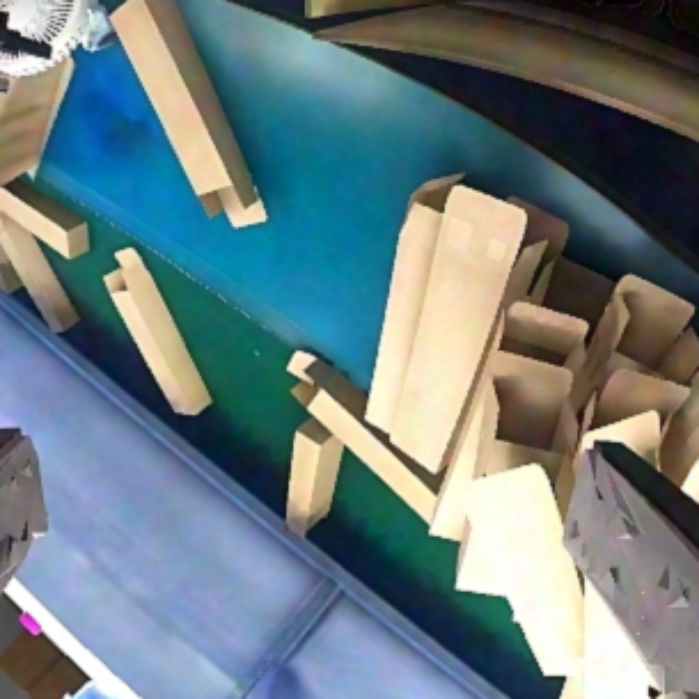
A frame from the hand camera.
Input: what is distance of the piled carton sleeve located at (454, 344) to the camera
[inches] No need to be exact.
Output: 21 in.
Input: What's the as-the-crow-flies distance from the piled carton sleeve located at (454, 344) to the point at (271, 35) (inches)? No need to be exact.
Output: 15 in.
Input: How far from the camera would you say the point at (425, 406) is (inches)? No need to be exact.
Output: 23 in.
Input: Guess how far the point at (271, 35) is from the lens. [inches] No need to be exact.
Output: 22 in.
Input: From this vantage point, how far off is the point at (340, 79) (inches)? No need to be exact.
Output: 21 in.
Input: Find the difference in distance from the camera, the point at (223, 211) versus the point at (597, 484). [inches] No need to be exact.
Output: 26 in.
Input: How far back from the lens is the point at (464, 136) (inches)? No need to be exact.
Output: 20 in.
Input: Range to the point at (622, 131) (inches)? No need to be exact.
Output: 43 in.
